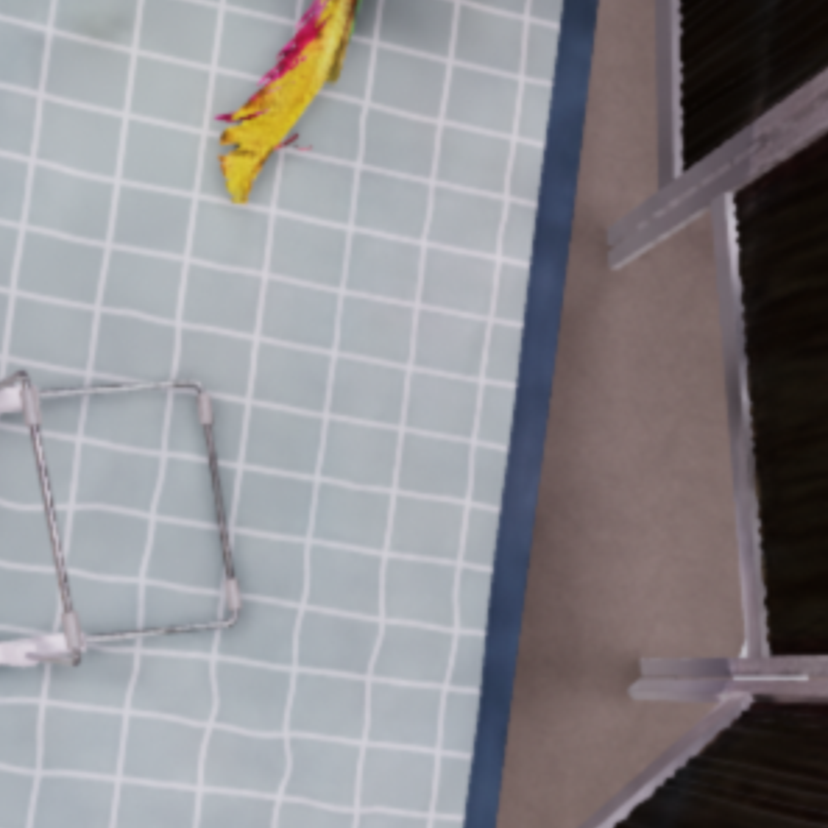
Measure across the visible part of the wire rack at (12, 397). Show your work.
Actual size ≈ 14.6 cm
Edges: (58, 387), (106, 640)
Size in pixels = √((106 - 58)² + (640 - 387)²) = 258 px
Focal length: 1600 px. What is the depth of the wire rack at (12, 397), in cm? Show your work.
Depth = focal length · actual size / size in pixels = 1600 · 14.6 / 258 = 90.5 cm
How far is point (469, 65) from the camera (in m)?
0.985
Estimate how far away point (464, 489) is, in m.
0.979
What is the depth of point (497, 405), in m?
0.986
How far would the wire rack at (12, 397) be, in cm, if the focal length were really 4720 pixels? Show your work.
Depth = focal length · actual size / size in pixels = 4720 · 14.6 / 258 = 267.1 cm
